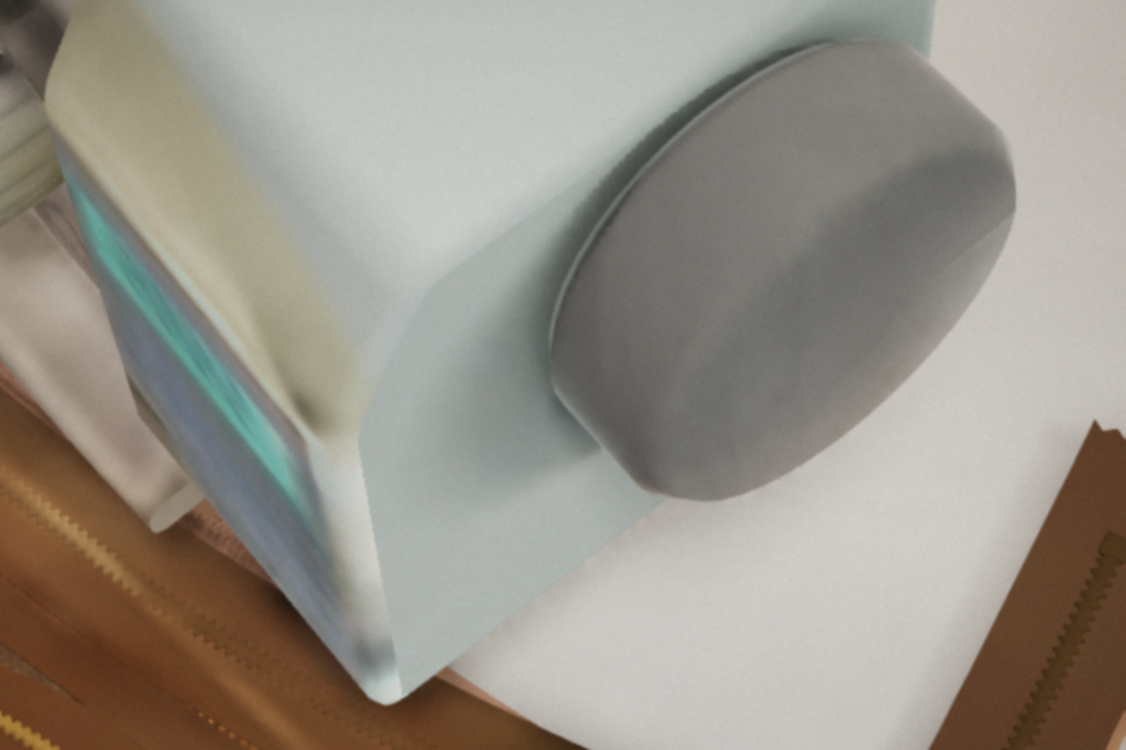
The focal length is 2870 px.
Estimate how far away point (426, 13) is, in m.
0.426
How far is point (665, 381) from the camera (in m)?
0.418
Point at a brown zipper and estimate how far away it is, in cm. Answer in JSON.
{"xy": [55, 651], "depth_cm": 59.4}
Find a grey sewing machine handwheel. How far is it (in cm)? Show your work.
Pixel: (908, 191)
Endpoints: (602, 445), (958, 89)
Size in the image = √((958 − 602)² + (445 − 89)²) = 503 px
Physical size ≈ 7.5 cm
Distance from the camera = focal length × physical size ÷ size in the image = 2870 × 7.5 ÷ 503 = 42.8 cm
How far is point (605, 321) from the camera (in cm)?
42.2
